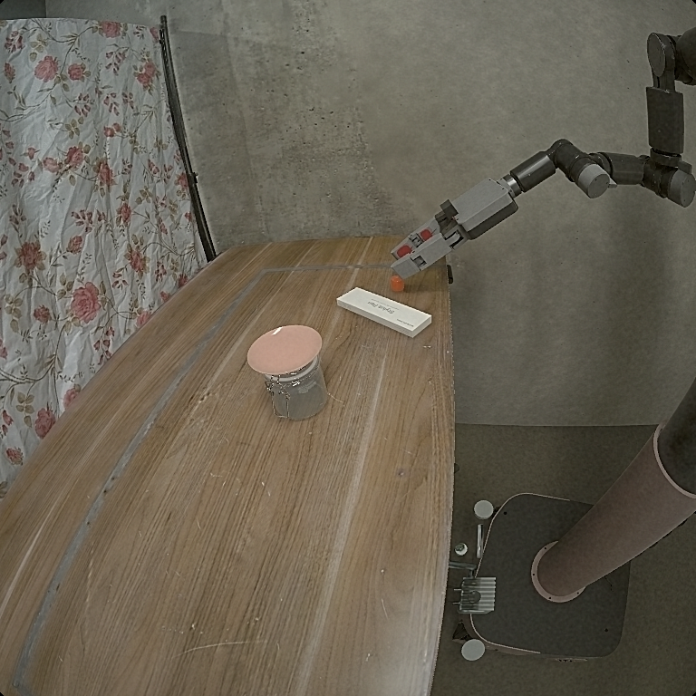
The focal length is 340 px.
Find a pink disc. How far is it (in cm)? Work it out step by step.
Position in the image: (282, 351)
Endpoints: (248, 362), (320, 338)
Apparent span = sqrt((320 - 248)^2 + (362 - 338)^2) = 76 px
True span: about 9.8 cm
Distance = focal length * true span / apparent span = 340 * 9.8 / 76 = 43.8 cm
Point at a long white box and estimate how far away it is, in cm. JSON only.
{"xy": [394, 314], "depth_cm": 60.8}
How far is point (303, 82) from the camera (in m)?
0.738
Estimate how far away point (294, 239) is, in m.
1.070
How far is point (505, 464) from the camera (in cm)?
124.1
